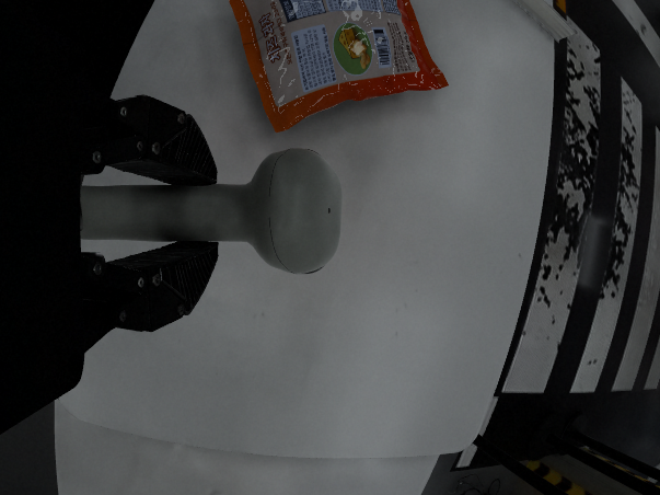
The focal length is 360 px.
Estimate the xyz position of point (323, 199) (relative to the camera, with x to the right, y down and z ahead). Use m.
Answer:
(-0.003, -0.023, 0.172)

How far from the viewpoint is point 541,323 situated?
5.228 feet

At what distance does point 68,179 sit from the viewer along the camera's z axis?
0.066 m

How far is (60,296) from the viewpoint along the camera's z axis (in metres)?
0.064

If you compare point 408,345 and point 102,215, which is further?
point 408,345

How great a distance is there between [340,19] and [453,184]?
244 mm

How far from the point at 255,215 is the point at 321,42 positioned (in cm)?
23.9

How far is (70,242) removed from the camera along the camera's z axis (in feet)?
0.222

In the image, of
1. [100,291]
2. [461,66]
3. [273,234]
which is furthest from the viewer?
[461,66]

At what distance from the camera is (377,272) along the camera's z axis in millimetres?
409

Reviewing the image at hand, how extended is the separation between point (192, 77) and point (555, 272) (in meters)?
1.847

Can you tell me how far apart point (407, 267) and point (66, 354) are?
389 mm

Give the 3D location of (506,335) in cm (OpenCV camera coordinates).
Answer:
(26.8, 13.4, 49.1)

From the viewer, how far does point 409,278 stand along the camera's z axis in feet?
1.391

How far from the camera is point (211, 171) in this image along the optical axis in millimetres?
186

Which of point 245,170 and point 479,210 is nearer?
point 245,170

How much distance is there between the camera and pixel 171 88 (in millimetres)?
318
